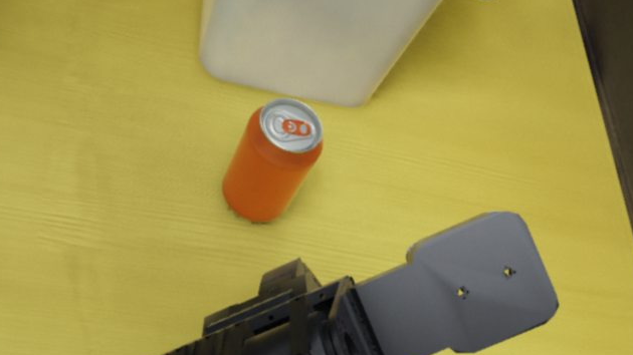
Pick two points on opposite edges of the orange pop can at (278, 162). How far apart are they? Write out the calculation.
Actual size ≈ 6.3 cm
Endpoints: (239, 143), (306, 176)
Size in pixels = √((306 - 239)² + (176 - 143)²) = 75 px
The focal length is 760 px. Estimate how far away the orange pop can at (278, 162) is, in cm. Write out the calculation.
Distance from the camera = focal length · actual size / size in pixels = 760 · 6.3 / 75 = 63.8 cm
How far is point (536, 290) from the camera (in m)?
0.30
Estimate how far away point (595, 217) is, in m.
0.85
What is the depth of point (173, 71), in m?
0.76
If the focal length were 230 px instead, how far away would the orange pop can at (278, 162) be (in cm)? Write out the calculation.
Distance from the camera = focal length · actual size / size in pixels = 230 · 6.3 / 75 = 19.3 cm
